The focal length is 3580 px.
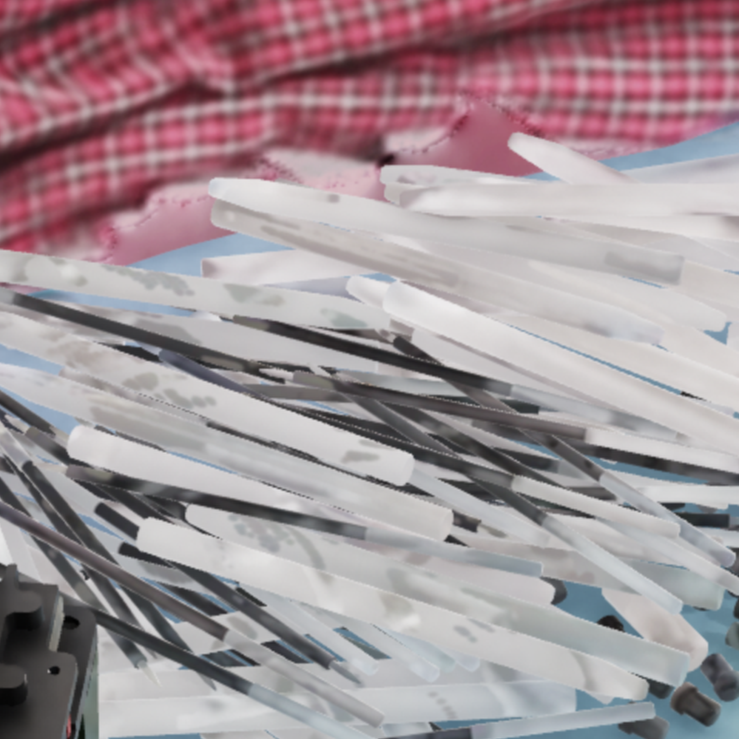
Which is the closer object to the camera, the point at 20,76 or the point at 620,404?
the point at 620,404

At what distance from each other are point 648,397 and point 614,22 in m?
0.156

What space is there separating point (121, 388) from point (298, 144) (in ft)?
0.362

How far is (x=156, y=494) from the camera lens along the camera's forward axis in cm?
86.3

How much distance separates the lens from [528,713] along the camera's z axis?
32.92 inches

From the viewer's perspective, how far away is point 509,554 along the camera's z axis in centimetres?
87.6

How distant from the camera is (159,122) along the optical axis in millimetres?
963

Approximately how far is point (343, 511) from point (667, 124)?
0.197 meters

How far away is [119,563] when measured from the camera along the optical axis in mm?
856

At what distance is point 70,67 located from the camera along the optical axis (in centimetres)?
96.4

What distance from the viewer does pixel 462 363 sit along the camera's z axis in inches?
36.18

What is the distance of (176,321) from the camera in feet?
3.028

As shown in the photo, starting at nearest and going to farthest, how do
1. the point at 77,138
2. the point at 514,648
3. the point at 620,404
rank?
the point at 514,648 < the point at 620,404 < the point at 77,138

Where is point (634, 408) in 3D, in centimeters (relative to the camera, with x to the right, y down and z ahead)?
(6.6, 1.0, 88.8)

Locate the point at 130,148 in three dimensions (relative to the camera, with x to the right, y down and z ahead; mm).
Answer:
(-64, -59, 962)

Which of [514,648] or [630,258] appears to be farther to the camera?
[630,258]
